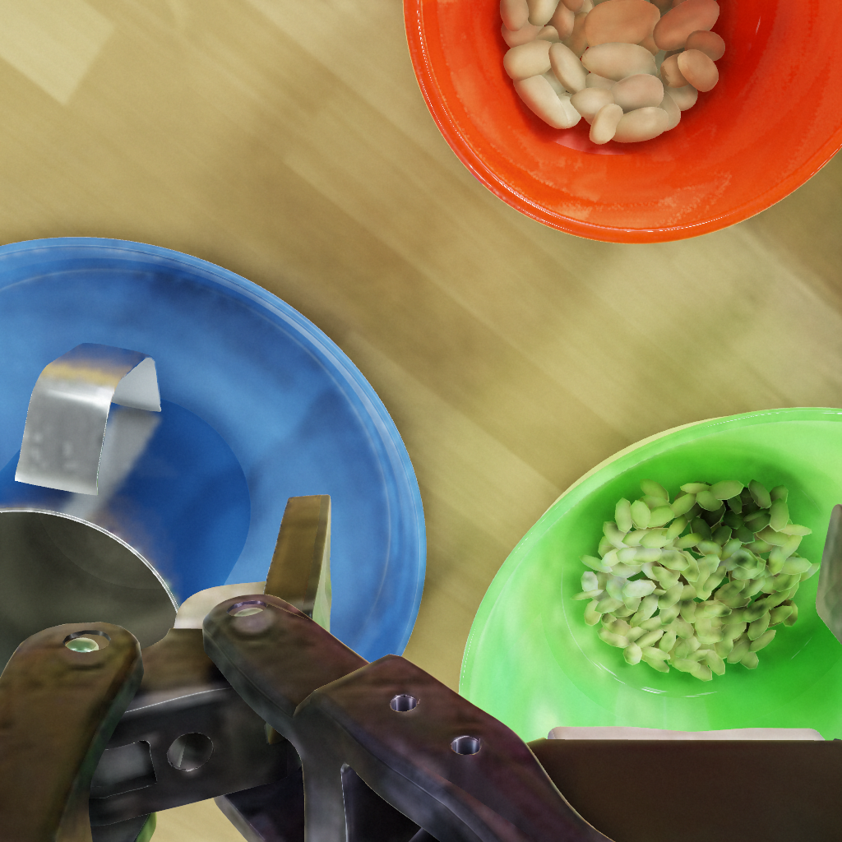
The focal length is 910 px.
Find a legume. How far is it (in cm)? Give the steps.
Pixel: (632, 55)
Edges: (583, 66), (653, 56)
Apparent span = √((653 - 583)² + (66 - 56)²) = 71 px
True span ≈ 1.9 cm
Depth = focal length × true span / apparent span = 910 × 1.9 / 71 = 24.4 cm
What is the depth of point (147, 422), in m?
0.253
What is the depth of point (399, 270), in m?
0.267
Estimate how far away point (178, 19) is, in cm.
24.4
